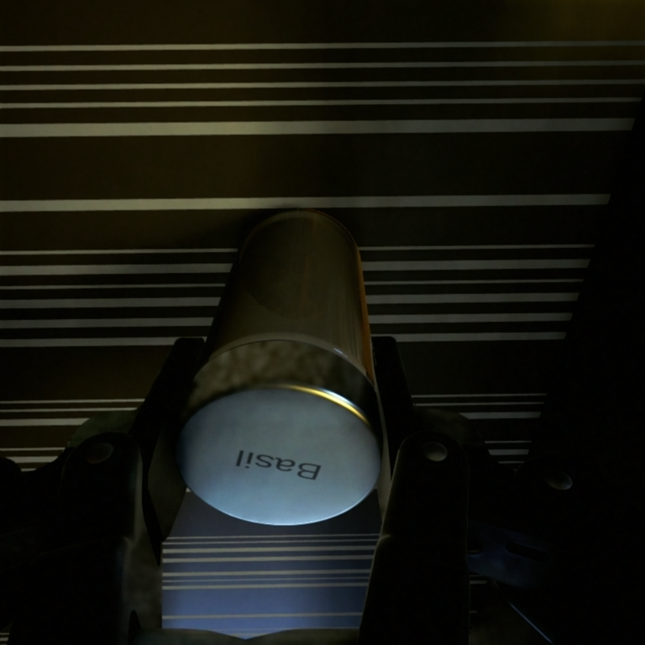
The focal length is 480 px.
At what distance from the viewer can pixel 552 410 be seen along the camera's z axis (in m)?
0.206

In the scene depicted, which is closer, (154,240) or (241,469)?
(241,469)

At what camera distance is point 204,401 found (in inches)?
3.47

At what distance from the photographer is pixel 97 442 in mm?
83

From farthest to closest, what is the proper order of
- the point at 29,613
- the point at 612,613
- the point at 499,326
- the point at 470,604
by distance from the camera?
the point at 470,604
the point at 499,326
the point at 612,613
the point at 29,613

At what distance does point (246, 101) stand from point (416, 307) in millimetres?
95

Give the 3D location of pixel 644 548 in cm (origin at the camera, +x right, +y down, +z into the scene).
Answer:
(4.4, 3.1, 6.5)

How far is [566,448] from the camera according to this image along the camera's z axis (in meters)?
0.194

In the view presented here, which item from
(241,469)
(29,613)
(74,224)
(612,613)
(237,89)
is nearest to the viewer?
(29,613)

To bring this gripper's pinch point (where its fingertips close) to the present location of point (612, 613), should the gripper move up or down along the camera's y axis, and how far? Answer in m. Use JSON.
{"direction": "down", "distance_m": 0.035}

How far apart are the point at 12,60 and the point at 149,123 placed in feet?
0.132

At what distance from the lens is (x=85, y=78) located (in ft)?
0.465

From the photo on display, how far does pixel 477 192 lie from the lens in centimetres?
16.2

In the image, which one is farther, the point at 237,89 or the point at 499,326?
the point at 499,326

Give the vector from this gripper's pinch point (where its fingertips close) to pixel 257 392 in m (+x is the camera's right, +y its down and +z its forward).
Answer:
(-0.003, 0.002, -0.042)

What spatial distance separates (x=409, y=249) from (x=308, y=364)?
0.311ft

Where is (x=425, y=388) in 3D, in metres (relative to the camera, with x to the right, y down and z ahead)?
(0.045, 0.029, 0.208)

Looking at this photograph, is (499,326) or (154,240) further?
(499,326)

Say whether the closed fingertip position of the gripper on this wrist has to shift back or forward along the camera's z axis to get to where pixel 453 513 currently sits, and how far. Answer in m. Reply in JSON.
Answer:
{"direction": "back", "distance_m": 0.058}

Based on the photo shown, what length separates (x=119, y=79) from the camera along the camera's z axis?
0.142 metres

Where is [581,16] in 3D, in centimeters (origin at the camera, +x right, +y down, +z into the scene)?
(7.3, -8.7, 13.5)

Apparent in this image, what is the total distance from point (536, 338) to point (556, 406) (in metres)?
0.032

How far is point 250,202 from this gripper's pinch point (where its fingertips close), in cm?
6.4

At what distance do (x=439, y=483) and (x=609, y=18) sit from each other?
0.141 metres

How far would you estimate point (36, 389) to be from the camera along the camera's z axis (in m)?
0.205

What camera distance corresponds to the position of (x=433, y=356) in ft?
0.651

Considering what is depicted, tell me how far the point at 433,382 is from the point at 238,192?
11.3 cm
